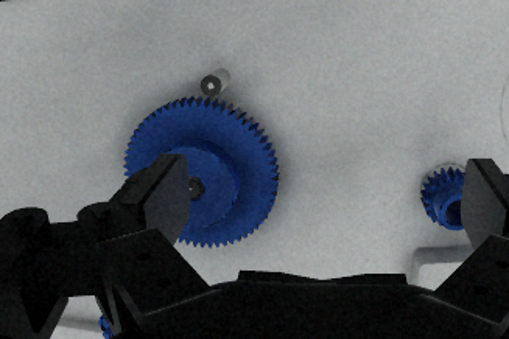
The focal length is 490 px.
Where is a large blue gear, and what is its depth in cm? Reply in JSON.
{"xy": [249, 184], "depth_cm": 18.7}
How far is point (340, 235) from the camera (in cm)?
20.1
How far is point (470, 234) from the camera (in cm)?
13.4
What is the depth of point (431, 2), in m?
0.179
